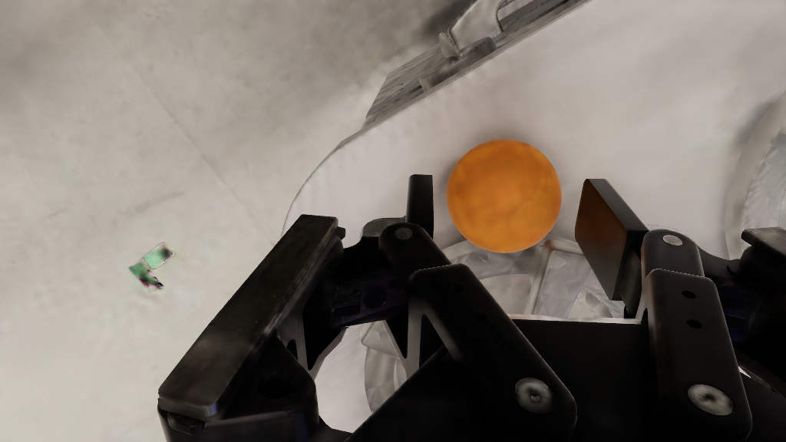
Which side of the fingers is the spot at pixel [366, 150] on, and how far over? Roughly is fine. Don't use digits.
left five centimetres
Distance from the end of the fingers to the spot at pixel [433, 89], please. Roughly is fine. Don't use digits.
six centimetres
Tell me how much farther the gripper must advance to line up with the spot at pixel [452, 94]. Roughly is fine. Don't use digits.
four centimetres
What distance along the pointing axis separates the jaws from the spot at pixel [366, 150]? Roughly is fine. Don't use digits.
four centimetres
left or right of the gripper, the spot at pixel [452, 94]?
left
